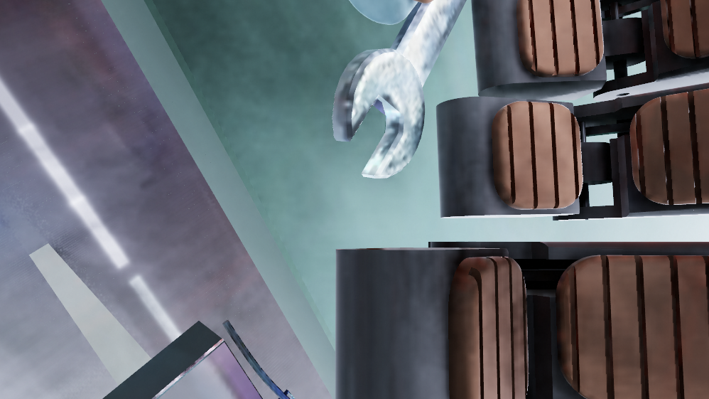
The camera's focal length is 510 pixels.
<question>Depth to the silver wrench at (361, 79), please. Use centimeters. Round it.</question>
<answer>roughly 8 cm</answer>
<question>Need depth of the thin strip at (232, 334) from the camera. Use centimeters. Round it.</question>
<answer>roughly 20 cm</answer>
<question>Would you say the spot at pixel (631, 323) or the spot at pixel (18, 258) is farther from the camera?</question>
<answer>the spot at pixel (18, 258)</answer>
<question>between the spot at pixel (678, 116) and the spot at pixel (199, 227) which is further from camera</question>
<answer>the spot at pixel (199, 227)</answer>
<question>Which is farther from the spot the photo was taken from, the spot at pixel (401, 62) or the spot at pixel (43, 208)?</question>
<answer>the spot at pixel (43, 208)</answer>
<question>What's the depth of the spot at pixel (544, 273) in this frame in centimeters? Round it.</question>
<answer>roughly 7 cm</answer>
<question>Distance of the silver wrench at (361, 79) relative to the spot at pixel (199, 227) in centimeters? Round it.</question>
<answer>roughly 91 cm</answer>
